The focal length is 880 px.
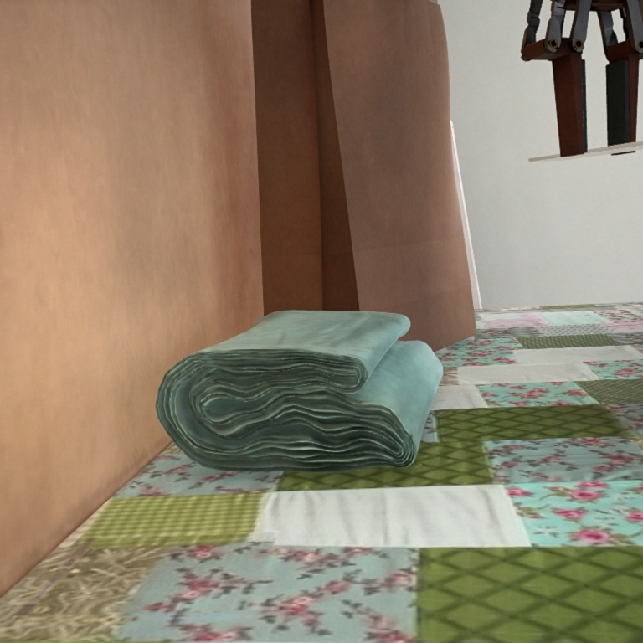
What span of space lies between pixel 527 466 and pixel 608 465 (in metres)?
0.040

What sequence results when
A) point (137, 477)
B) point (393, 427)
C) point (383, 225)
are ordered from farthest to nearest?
1. point (383, 225)
2. point (137, 477)
3. point (393, 427)

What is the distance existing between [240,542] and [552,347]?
0.535 m

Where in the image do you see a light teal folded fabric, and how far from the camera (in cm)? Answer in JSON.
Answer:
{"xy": [336, 379], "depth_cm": 44.6}

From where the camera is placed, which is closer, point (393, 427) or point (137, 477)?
point (393, 427)

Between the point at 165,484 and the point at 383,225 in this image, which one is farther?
the point at 383,225

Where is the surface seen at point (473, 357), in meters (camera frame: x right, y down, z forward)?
(0.138, 0.033, 0.801)

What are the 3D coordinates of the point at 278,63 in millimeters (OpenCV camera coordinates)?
(-36, -216, 740)

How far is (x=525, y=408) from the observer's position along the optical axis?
582 millimetres

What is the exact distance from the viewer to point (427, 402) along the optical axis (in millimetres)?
533

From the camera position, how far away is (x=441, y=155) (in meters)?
0.831

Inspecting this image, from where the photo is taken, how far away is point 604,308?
1.128m

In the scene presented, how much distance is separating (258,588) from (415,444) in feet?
0.478

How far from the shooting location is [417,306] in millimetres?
812

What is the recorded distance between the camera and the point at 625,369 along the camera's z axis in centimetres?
69.9

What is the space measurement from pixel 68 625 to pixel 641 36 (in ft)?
1.626

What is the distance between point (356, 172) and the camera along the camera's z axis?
72.1cm

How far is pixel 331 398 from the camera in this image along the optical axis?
0.447 meters
